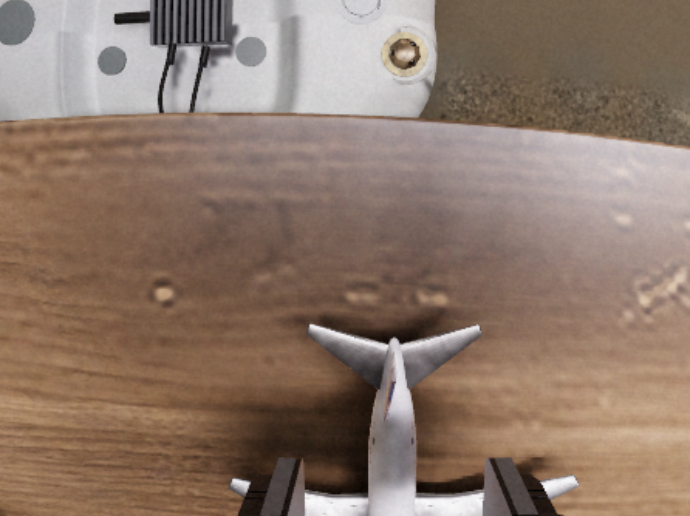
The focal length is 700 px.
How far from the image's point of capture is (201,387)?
0.809 ft

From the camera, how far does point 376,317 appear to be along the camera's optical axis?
0.783 ft

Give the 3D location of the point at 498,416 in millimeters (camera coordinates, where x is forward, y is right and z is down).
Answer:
(244, 55, 56)

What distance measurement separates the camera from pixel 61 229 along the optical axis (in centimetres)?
23.7

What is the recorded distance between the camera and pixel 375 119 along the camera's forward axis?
0.226 metres

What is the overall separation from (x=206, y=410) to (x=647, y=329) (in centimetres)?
16.2

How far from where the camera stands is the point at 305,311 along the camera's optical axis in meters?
0.239

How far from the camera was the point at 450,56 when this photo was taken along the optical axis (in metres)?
1.039

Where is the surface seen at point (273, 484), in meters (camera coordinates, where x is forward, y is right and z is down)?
(0.173, -0.019, 0.058)

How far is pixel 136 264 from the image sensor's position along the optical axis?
0.783 ft

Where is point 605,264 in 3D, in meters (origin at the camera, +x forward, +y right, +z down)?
(0.231, 0.089, 0.001)

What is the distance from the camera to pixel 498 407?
24.3cm

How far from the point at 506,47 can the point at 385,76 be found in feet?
1.338

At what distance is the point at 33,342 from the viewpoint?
24.6 centimetres

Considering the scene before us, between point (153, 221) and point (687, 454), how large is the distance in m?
0.218
